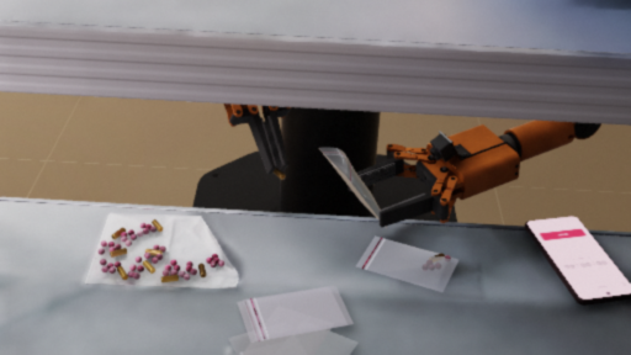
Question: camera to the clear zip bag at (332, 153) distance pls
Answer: approx. 41 inches

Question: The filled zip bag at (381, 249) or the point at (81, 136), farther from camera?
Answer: the point at (81, 136)

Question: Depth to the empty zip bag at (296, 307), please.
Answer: approx. 40 inches

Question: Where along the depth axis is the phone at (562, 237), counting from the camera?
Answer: approx. 45 inches

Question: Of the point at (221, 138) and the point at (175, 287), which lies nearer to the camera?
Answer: the point at (175, 287)

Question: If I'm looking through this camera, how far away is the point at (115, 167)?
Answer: approx. 96 inches

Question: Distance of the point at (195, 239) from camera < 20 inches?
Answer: no

